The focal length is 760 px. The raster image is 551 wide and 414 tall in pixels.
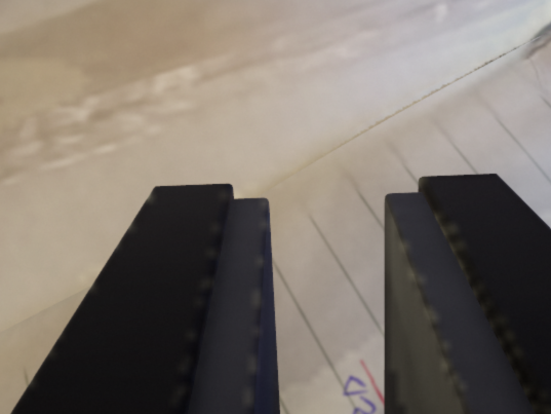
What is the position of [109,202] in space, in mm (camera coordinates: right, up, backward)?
(-24, 1, -108)

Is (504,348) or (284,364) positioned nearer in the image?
(504,348)

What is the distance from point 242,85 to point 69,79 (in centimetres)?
2.5

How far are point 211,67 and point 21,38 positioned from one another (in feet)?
0.094

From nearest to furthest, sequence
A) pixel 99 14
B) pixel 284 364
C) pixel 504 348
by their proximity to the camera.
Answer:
pixel 504 348 → pixel 284 364 → pixel 99 14

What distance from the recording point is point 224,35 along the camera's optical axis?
111 mm

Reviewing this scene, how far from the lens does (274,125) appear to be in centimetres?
11.0

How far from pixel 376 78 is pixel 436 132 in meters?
0.013

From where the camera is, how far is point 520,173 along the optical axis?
0.097 meters

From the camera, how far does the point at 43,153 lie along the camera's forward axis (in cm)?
10.9

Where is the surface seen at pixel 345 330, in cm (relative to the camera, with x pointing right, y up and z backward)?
(0.8, -1.5, -9.2)

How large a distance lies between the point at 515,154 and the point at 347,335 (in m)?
0.033

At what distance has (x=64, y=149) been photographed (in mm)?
109

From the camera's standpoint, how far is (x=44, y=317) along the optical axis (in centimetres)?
10.6

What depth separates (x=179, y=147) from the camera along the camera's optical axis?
10.9 centimetres

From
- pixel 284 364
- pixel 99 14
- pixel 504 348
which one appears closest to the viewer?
pixel 504 348

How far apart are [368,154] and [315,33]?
0.020 m

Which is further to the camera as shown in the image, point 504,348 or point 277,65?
point 277,65

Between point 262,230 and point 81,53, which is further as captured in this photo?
point 81,53

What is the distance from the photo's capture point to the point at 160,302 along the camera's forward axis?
0.043 m

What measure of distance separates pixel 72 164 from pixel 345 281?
1.68 inches

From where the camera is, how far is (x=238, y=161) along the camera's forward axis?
0.359 feet

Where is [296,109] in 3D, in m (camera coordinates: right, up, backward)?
(0.003, 0.014, -0.110)
